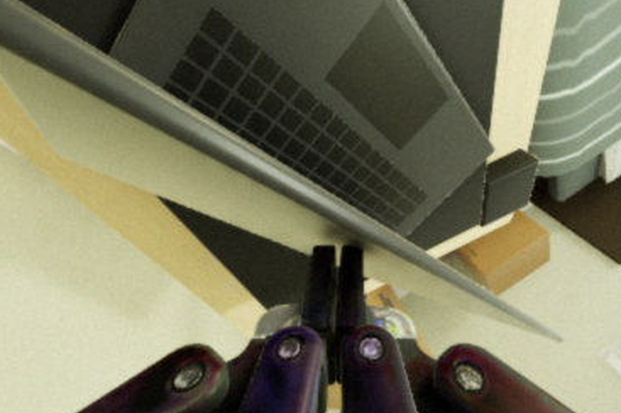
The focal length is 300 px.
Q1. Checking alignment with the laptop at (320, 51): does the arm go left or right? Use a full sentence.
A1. In this image, the laptop at (320, 51) sits on the gripper's left.

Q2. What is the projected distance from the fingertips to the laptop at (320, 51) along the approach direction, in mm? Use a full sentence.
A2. The fingertips would draw level with the laptop at (320, 51) after a forward move of 167 mm.

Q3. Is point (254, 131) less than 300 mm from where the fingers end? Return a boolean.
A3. true

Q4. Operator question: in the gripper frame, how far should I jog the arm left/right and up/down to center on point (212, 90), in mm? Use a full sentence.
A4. Aligning the claw with point (212, 90) in gripper coordinates takes 93 mm left and 51 mm up.

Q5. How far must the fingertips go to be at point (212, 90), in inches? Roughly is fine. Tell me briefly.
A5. Straight-line range from the fingertips to point (212, 90): 7 in.

